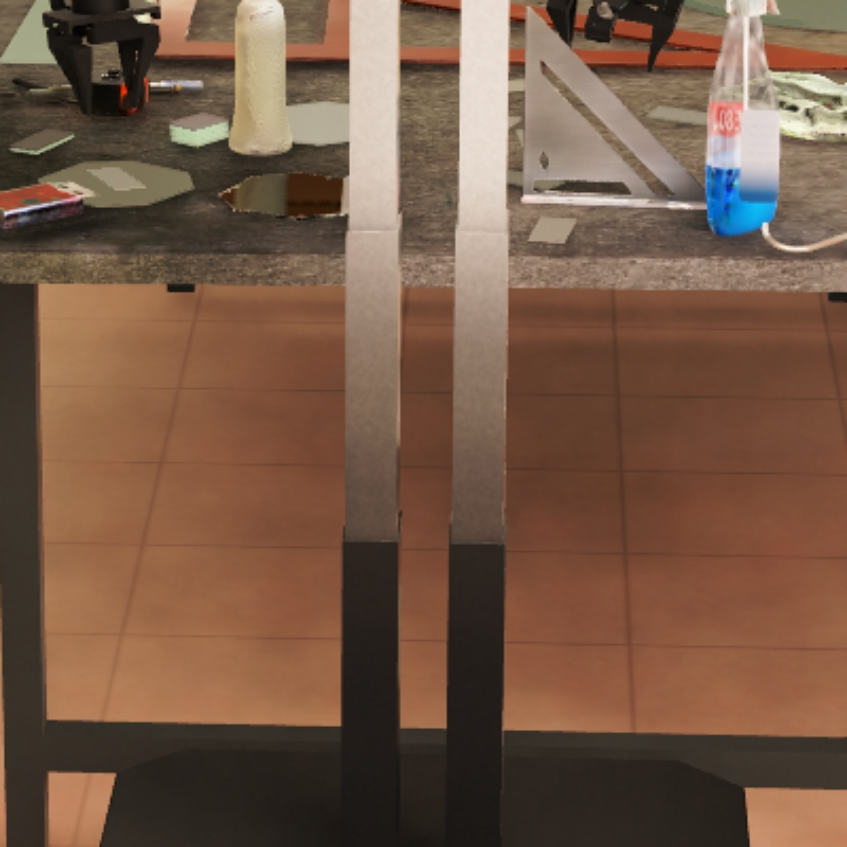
(1) Figure out the length of the spray bottle near (757,123).
Solution: 0.7 ft or so.
(2) Camera distance of the small red box near (60,197)?
Solution: The small red box near (60,197) sits about 14.4 ft away.
(3) What is the Euclidean distance between the small red box near (60,197) and the spray bottle near (757,123)?
Solution: I'd say 2.2 ft.
